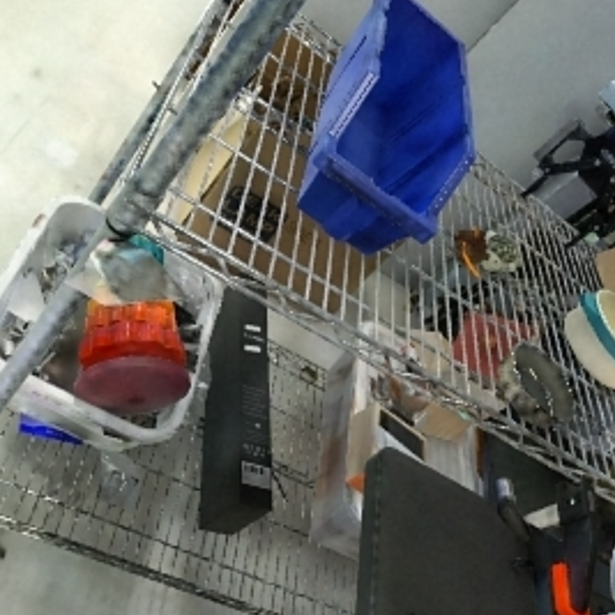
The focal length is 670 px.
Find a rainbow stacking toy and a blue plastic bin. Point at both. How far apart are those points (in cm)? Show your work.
Rainbow stacking toy: pixel (114, 395), depth ≈ 88.6 cm
Blue plastic bin: pixel (395, 102), depth ≈ 91.1 cm
Difference across the image ≈ 54.2 cm
Depth difference = 91.1 − 88.6 = 2.5 cm
Distance = √(difference across the image² + depth difference²) = √(54.2² + 2.5²) = 54.3 cm
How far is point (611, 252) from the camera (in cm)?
111.9
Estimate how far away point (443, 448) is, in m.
1.295
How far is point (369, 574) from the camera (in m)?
0.418
